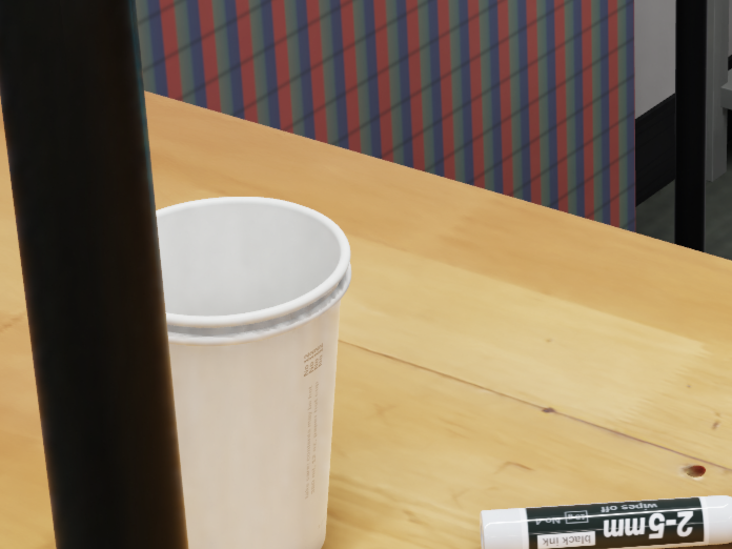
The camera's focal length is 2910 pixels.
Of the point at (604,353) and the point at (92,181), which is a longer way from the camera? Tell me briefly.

The point at (604,353).

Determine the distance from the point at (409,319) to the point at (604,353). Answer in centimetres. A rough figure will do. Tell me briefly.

Somewhere around 9 cm.

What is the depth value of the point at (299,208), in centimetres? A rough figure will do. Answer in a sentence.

The depth is 104 cm.

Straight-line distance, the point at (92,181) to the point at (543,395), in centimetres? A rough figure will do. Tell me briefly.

Around 57 cm.

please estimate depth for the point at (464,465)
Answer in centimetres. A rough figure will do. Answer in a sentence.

I'd estimate 110 cm.

